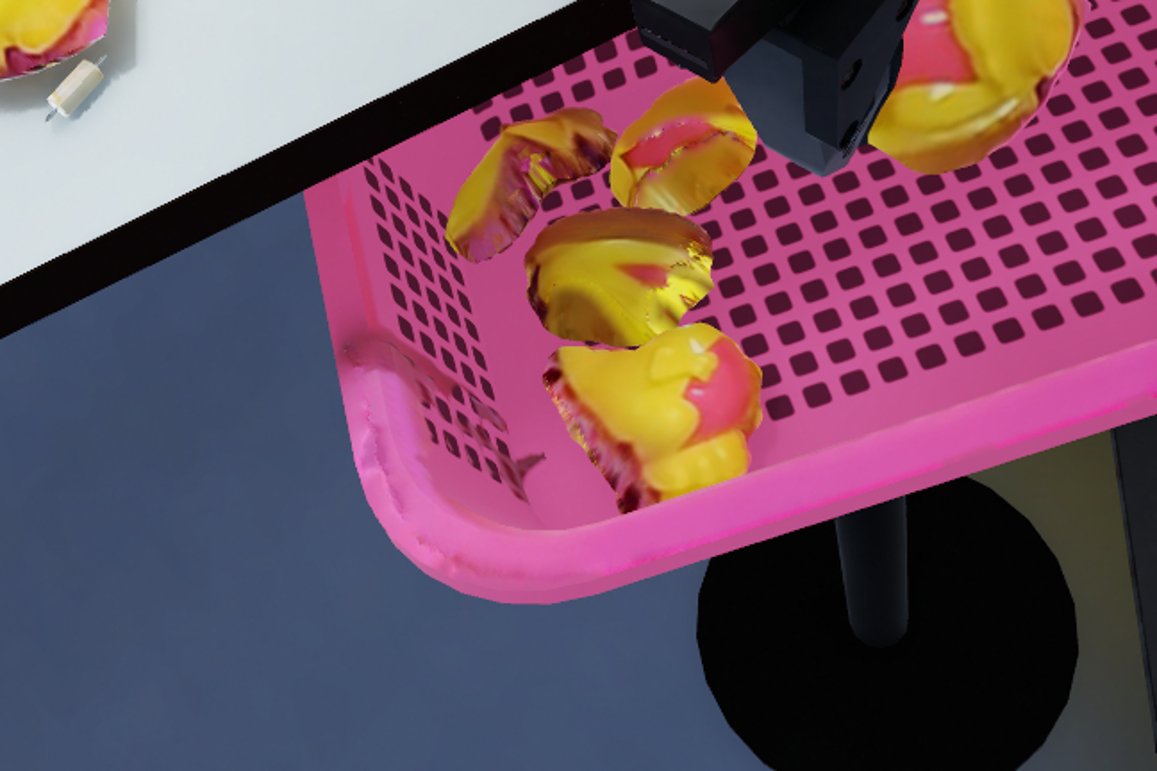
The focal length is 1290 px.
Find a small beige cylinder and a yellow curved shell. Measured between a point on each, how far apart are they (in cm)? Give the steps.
Small beige cylinder: pixel (86, 77), depth ~ 36.3 cm
Yellow curved shell: pixel (572, 270), depth ~ 45.9 cm
Gap across the image ~ 15.1 cm
Depth gap = 45.9 - 36.3 = 9.6 cm
Straight-line distance = sqrt(gap across the image**2 + depth gap**2) = sqrt(15.1**2 + 9.6**2) = 17.9 cm
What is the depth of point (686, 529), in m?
0.341
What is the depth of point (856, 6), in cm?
20.8
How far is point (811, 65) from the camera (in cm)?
21.2
